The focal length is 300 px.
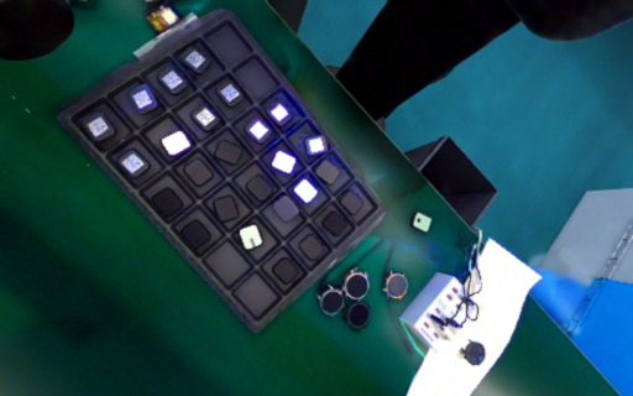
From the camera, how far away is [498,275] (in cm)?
67.0

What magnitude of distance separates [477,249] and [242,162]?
1.737 feet

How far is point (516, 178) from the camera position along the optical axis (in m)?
1.661

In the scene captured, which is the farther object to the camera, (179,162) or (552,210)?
(552,210)

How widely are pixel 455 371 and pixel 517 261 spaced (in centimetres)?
28.2

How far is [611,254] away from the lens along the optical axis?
1.416 meters

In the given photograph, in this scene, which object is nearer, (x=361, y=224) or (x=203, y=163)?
(x=203, y=163)

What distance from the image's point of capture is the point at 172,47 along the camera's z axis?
0.519 metres

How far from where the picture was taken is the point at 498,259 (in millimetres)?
672

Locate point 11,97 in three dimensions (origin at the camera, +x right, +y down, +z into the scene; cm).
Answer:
(-46.9, -15.5, 46.0)

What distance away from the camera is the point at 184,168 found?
49.8 centimetres

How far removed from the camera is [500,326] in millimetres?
663

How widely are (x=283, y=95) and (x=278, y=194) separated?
186mm

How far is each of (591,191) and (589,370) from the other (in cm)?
149.0

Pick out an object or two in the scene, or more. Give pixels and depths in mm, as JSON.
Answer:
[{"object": "black compartment tray", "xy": [262, 288], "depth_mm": 529}]

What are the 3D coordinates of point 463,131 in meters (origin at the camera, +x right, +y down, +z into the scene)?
(0.779, -0.351, 1.588)

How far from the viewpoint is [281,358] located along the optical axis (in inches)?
21.28

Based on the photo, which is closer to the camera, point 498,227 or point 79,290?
point 79,290
